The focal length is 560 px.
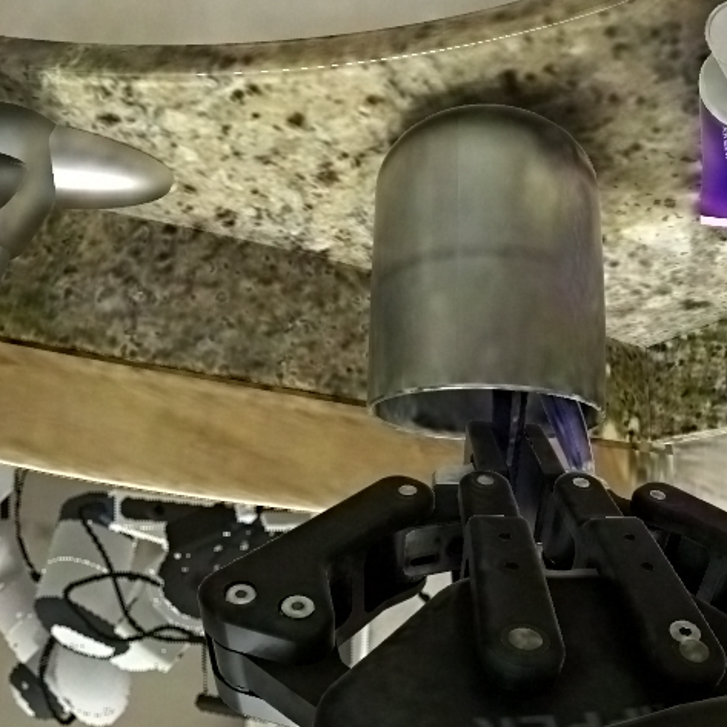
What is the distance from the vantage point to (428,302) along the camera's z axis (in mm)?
158

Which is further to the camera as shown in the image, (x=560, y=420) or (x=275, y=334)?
(x=275, y=334)

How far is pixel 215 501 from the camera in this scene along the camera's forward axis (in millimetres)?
276

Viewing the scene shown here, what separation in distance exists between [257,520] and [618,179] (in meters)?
0.241

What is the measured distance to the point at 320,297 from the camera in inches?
12.25

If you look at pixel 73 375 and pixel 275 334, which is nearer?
pixel 73 375

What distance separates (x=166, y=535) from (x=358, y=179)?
19.6 cm

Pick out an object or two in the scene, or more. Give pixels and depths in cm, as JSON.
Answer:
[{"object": "grey metal cup", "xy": [481, 220], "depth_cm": 15.8}]

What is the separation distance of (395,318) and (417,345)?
0.044 ft

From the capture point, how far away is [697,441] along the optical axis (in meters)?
0.358

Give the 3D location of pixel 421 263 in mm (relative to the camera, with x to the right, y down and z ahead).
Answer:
(17, -30, 163)

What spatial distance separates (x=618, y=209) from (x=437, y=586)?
0.229 m

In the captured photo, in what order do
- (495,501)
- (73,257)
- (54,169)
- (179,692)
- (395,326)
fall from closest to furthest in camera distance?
(495,501) < (395,326) < (54,169) < (179,692) < (73,257)

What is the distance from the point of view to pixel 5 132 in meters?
0.189

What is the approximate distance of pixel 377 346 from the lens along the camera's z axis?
0.568ft

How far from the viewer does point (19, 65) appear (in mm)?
172

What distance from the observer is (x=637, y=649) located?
71 millimetres

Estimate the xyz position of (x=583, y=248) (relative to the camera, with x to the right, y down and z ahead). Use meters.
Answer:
(0.068, -0.036, 0.163)
